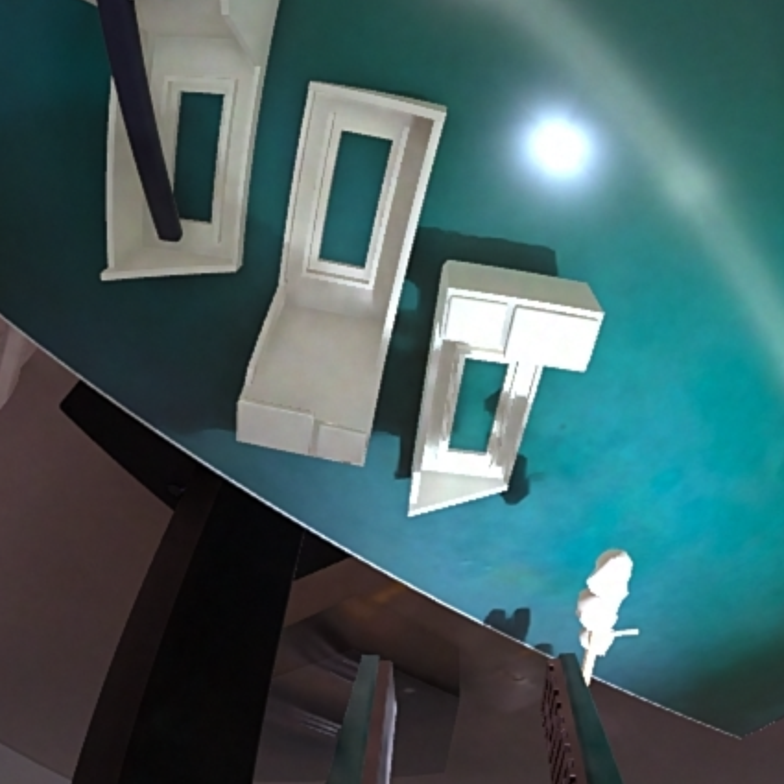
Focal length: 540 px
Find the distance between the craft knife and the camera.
Approximately 11.2 centimeters

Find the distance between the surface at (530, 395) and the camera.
Approximately 22.6 centimeters

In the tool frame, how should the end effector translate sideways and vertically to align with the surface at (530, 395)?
Right 2.9 centimeters; up 3.8 centimeters

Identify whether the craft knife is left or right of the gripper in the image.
Left

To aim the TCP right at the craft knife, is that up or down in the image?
Up

